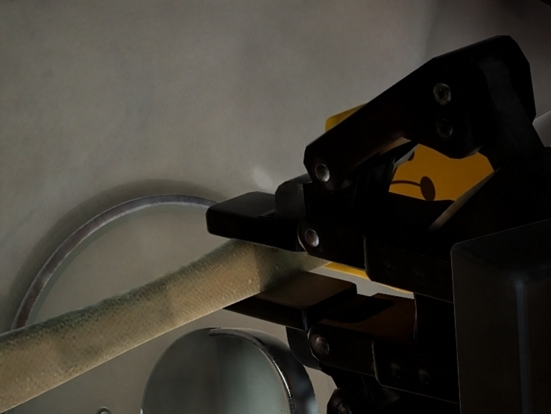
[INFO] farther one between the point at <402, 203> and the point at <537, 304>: The point at <402, 203>.
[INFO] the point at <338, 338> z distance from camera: 420 millimeters.
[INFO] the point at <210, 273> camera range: 428 millimeters.
